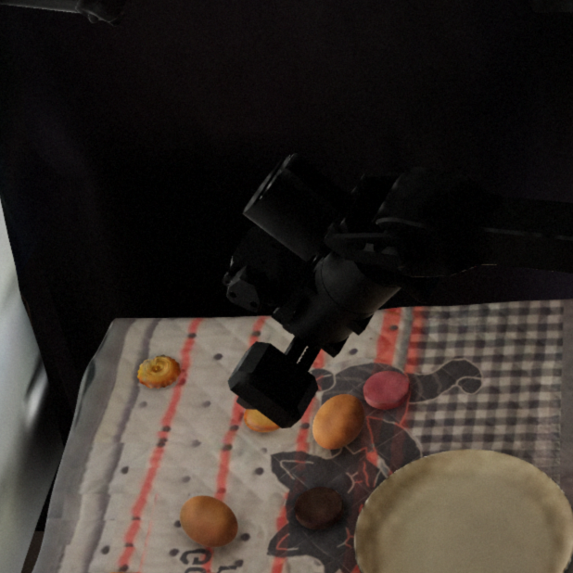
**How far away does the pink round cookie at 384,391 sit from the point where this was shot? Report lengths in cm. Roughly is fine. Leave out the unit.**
183

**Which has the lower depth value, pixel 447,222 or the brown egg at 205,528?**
pixel 447,222

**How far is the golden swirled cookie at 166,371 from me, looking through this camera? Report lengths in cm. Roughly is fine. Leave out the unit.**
189

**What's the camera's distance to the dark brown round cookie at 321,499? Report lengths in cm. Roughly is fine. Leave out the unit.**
174

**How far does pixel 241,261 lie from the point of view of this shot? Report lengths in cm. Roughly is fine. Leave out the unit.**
148

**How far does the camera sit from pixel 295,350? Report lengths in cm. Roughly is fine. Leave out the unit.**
149

